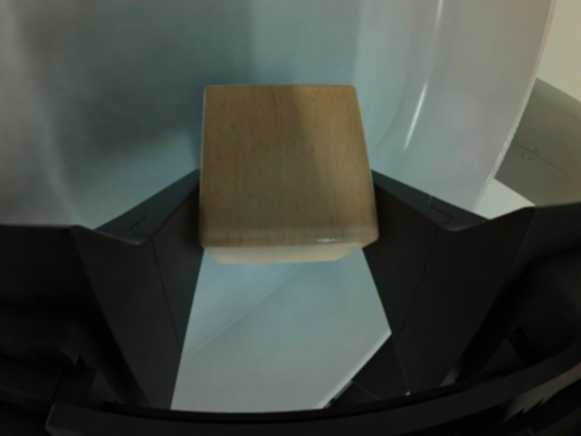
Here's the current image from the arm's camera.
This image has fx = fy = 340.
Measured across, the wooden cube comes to 4.4 cm.
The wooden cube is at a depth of 8.2 cm.
